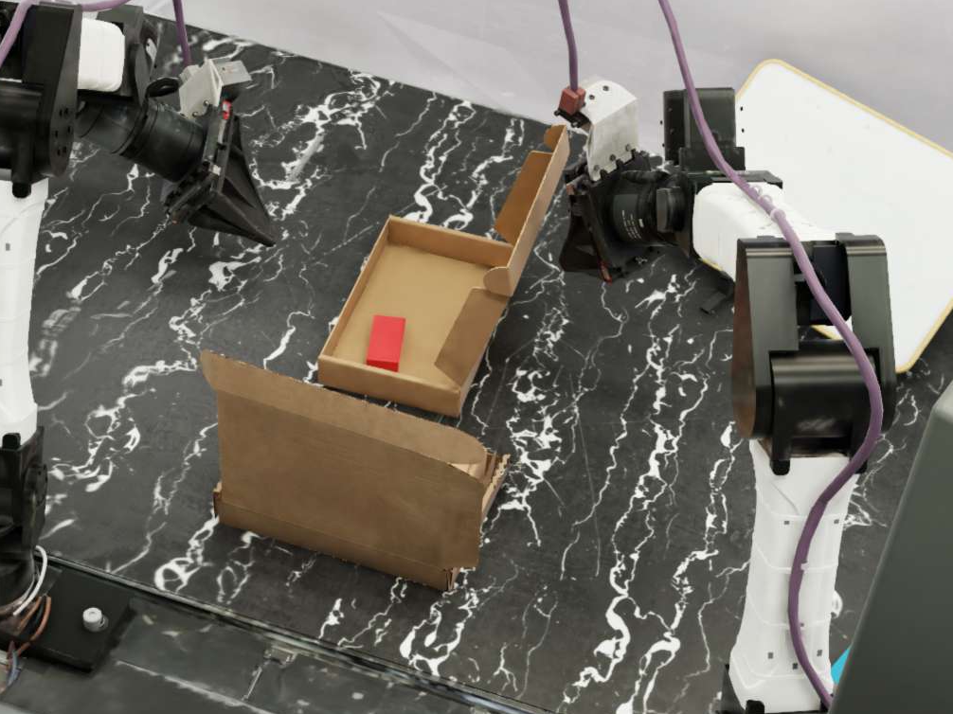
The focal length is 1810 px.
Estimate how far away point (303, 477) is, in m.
1.41
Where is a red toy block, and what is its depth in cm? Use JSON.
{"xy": [386, 355], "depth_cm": 162.5}
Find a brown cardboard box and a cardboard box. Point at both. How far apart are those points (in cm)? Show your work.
Brown cardboard box: at (350, 493), depth ≈ 141.0 cm
Cardboard box: at (428, 376), depth ≈ 163.3 cm
Difference across the image ≈ 9.9 cm
Depth difference = 163.3 - 141.0 = 22.3 cm
Distance = sqrt(difference across the image^2 + depth difference^2) = sqrt(9.9^2 + 22.3^2) = 24.4 cm
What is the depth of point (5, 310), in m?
1.29
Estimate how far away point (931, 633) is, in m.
0.69
